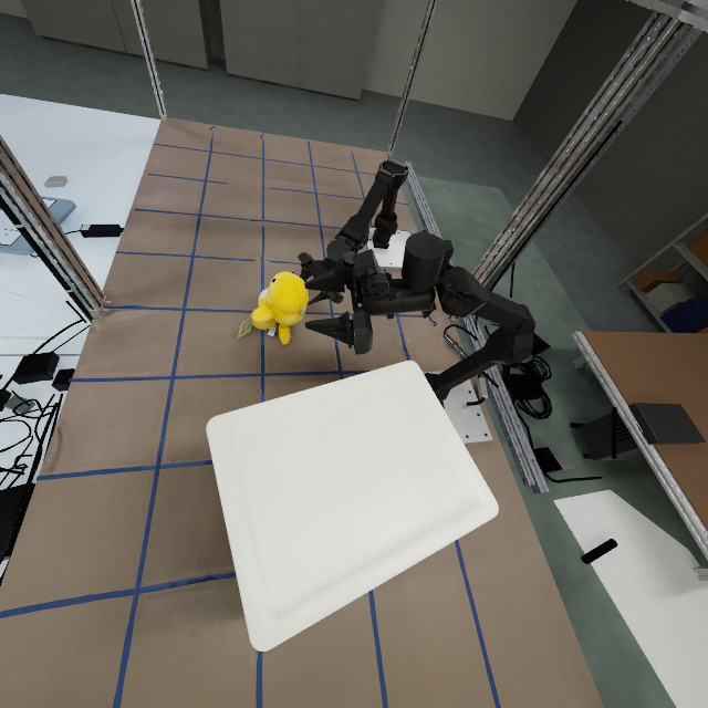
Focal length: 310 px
Query: From the viewpoint of this shot, is point (132, 268) under 200 cm away? Answer yes or no.
Result: Yes.
Query: Determine whether point (210, 534) or the yellow plush toy at (276, 303) is closer to the camera.
Result: point (210, 534)
Query: What is the Euclidean distance between the white box at (392, 470) and the yellow plush toy at (276, 303) in centimeters? Just the number.
Result: 59.4
Query: Does the white box at (392, 470) lie beyond 70 cm of the camera? Answer yes or no.
Result: No.
